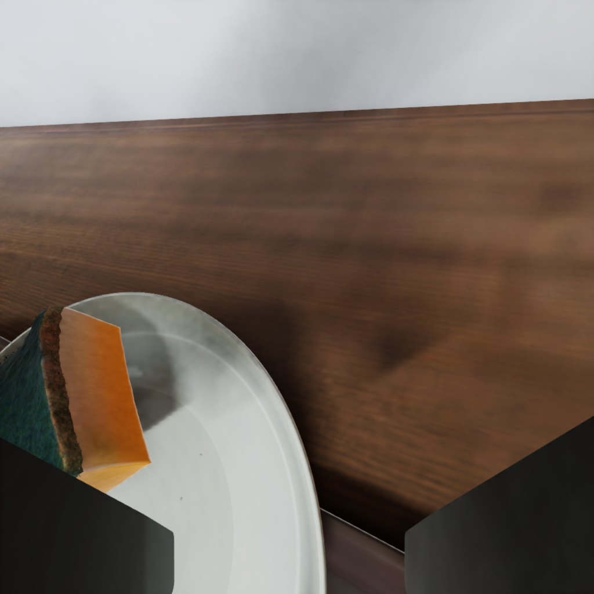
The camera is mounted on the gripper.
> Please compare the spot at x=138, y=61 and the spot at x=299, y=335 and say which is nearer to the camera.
the spot at x=299, y=335
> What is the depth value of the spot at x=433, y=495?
4.9 inches
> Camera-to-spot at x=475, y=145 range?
7.6 inches
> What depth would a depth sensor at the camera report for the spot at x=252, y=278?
7.6 inches
